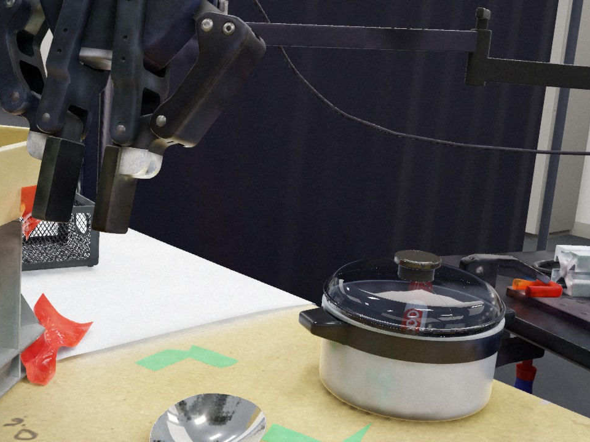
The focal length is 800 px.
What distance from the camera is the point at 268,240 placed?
193.1 cm

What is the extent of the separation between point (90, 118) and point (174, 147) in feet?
4.475

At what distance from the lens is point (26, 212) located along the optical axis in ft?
1.583

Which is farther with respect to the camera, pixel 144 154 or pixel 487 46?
pixel 487 46

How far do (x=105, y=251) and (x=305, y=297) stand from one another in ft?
4.138

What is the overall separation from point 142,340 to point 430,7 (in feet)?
5.902

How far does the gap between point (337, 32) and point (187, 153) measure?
0.828 meters

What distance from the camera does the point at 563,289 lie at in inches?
30.12

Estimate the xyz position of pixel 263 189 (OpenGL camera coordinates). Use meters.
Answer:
(-0.075, 0.074, -1.893)

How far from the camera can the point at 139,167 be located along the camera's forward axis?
0.341m

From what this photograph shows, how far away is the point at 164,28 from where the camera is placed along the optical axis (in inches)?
13.28

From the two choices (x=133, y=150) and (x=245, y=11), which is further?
(x=245, y=11)

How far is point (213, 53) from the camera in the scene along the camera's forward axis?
0.329 meters

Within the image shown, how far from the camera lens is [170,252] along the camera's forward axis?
876 mm

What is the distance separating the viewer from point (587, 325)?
0.694 m

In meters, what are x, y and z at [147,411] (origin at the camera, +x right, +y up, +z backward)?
(-0.091, -0.118, -0.492)

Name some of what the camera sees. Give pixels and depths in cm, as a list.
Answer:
- pot lid (421,288): 51.9 cm
- grey pot (454,389): 50.5 cm
- black mesh basket (93,246): 77.8 cm

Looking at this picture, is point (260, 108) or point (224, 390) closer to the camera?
point (224, 390)
